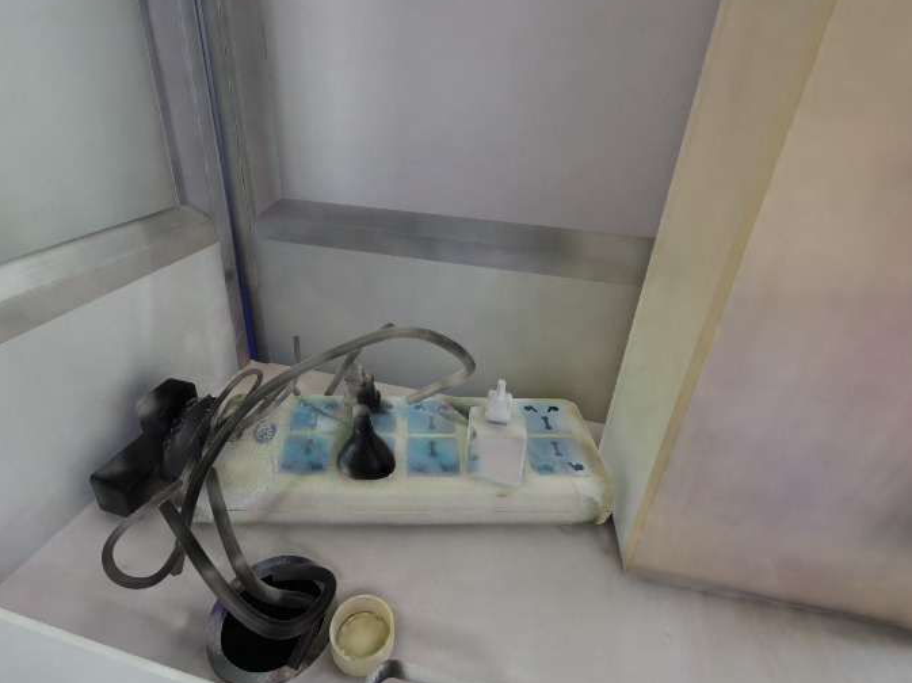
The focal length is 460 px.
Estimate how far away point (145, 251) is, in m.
0.306
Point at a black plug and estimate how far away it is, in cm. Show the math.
Pixel: (353, 461)
Opposite edges: (336, 459), (380, 436)
Size in pixels = sqrt((380 - 336)^2 + (459 - 436)^2) = 50 px
Actual size ≈ 3.0 cm
Distance from the camera = focal length * actual size / size in pixels = 460 * 3.0 / 50 = 27.6 cm
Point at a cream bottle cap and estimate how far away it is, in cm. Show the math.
Pixel: (361, 615)
Opposite edges: (329, 635), (394, 635)
Size in pixels = 394 - 329 = 65 px
Actual size ≈ 3.1 cm
Distance from the camera = focal length * actual size / size in pixels = 460 * 3.1 / 65 = 21.9 cm
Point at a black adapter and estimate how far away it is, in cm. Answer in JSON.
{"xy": [128, 484], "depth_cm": 27.2}
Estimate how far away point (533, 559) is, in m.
0.274
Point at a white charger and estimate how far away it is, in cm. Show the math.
Pixel: (484, 454)
Opposite edges: (467, 441), (524, 450)
Size in pixels = sqrt((524 - 467)^2 + (450 - 441)^2) = 58 px
Actual size ≈ 3.3 cm
Distance from the camera = focal length * actual size / size in pixels = 460 * 3.3 / 58 = 26.2 cm
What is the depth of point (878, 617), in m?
0.247
